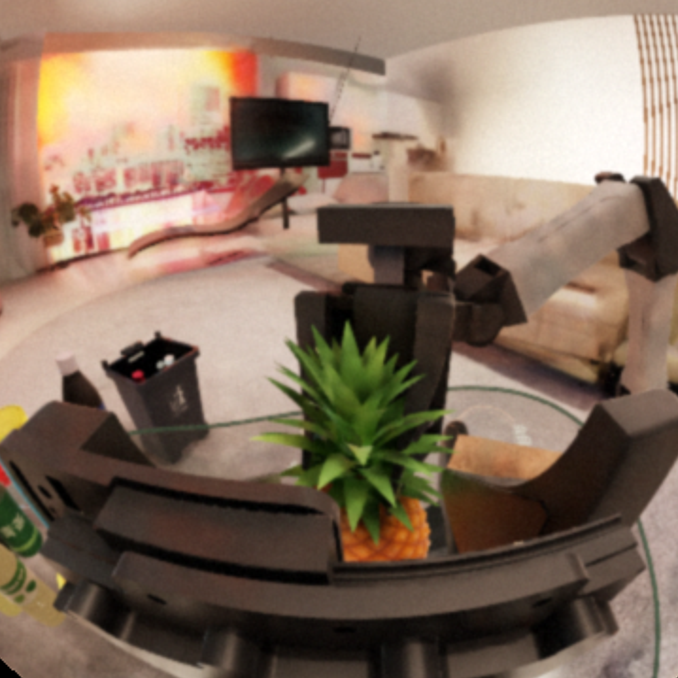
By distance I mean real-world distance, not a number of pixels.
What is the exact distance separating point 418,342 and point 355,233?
8.4 cm

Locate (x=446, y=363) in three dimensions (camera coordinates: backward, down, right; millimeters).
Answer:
(-209, 16, 65)

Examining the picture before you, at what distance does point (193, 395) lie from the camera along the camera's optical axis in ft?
3.333

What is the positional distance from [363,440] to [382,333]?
68 millimetres

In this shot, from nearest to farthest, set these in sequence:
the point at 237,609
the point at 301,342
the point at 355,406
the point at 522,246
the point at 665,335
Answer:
the point at 237,609 < the point at 355,406 < the point at 301,342 < the point at 522,246 < the point at 665,335

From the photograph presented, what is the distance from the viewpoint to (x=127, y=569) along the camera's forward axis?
2.8 centimetres

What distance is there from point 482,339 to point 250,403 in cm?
112.2

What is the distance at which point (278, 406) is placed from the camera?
1267 mm

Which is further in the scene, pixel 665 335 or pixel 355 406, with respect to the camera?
pixel 665 335

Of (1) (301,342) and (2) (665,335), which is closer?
(1) (301,342)

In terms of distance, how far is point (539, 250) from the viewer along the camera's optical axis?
0.272 m

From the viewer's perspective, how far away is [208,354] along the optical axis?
5.315ft

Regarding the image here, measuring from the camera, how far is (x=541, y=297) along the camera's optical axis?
284 millimetres

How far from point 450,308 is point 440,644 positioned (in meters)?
0.171

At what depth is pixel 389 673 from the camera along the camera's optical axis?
2.5cm

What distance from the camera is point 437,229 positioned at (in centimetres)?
20.7

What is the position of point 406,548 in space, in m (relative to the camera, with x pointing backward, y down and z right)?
(-0.196, 0.135, 0.041)
